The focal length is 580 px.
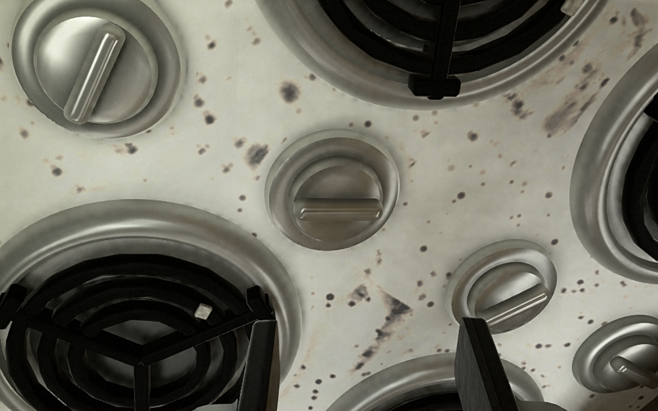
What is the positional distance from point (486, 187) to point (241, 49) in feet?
0.371

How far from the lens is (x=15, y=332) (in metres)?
0.218

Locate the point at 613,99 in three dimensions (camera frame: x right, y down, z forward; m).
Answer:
(0.109, -0.041, 0.223)

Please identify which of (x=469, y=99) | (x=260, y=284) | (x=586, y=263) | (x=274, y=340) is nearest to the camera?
(x=274, y=340)

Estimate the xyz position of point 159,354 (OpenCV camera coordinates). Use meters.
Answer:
(-0.068, 0.059, 0.233)

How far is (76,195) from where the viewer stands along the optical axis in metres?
0.211

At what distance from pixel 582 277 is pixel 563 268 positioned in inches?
0.52

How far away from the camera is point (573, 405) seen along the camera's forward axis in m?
0.324

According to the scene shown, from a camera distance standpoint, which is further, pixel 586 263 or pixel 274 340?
pixel 586 263

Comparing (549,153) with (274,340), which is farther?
(549,153)

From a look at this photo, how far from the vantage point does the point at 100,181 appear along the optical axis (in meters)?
0.209

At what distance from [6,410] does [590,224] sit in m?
0.266

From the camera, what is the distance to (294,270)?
24.4cm

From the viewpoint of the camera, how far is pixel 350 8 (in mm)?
189

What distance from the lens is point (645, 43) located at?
217 mm

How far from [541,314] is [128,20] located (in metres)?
0.223

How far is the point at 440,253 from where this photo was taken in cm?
25.3
